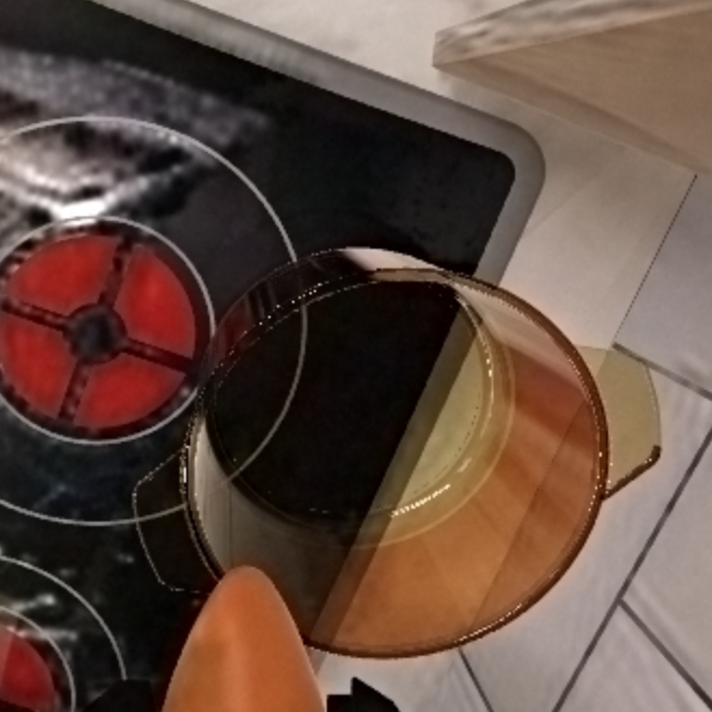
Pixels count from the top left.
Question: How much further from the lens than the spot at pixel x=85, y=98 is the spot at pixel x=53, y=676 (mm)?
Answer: 54

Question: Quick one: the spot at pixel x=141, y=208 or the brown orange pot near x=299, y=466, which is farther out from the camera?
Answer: brown orange pot near x=299, y=466

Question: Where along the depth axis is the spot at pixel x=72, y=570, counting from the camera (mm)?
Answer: 176

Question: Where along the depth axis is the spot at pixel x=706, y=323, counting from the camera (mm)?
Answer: 172

